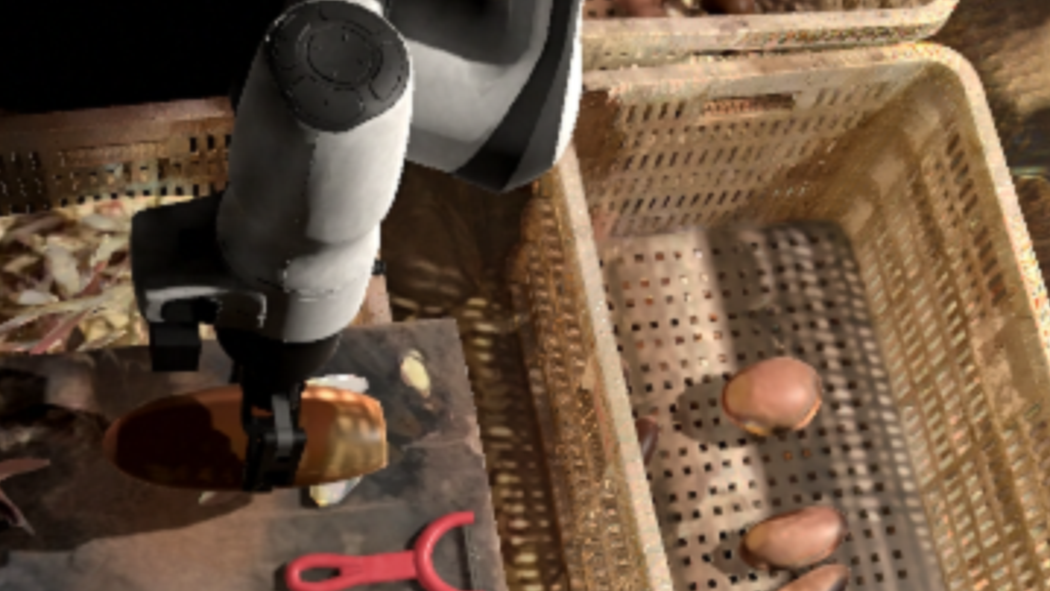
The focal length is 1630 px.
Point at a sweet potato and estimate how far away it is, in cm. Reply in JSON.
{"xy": [156, 446], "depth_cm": 102.3}
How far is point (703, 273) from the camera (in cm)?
155.5
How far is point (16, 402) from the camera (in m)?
1.133
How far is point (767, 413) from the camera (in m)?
1.452
